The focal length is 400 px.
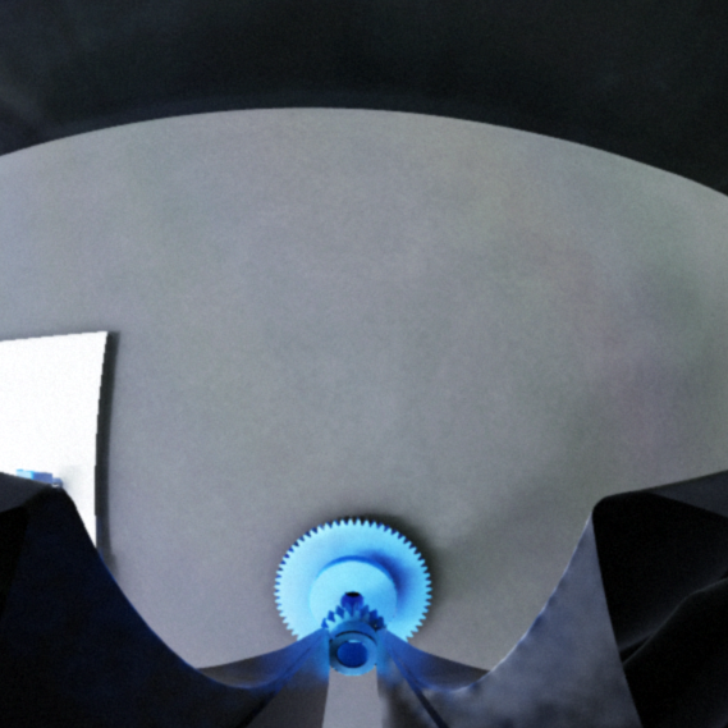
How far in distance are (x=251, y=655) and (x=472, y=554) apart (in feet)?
0.355

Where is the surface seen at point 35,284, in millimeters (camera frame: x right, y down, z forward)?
(-204, -48, 188)

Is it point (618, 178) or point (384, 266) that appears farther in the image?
point (618, 178)

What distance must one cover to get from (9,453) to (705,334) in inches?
16.12

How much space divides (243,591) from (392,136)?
10.06 inches

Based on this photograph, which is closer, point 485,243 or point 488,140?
point 485,243

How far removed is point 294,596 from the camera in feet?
0.464

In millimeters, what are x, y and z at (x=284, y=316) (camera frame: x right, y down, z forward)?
(-37, -22, 184)

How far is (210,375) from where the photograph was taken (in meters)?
0.176

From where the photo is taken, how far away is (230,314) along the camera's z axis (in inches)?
7.25

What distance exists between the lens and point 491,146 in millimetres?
218

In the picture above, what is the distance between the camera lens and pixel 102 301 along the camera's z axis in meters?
0.185

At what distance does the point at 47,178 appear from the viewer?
0.697ft

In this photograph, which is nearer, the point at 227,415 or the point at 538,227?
the point at 227,415

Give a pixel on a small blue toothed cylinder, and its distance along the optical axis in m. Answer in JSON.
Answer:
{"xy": [362, 658], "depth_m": 0.098}

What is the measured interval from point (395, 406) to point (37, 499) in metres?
0.165

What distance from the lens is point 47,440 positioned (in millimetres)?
157

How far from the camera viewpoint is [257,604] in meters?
0.149
